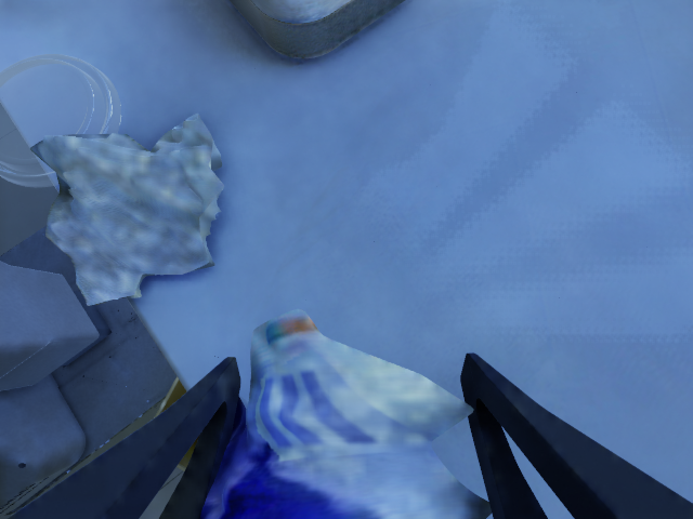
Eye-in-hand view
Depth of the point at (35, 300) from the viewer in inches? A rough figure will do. roughly 23 inches
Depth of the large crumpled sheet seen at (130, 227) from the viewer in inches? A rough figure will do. roughly 7 inches
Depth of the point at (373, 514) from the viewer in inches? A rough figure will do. roughly 4 inches
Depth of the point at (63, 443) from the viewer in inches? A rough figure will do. roughly 26 inches
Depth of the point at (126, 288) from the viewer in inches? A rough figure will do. roughly 7 inches
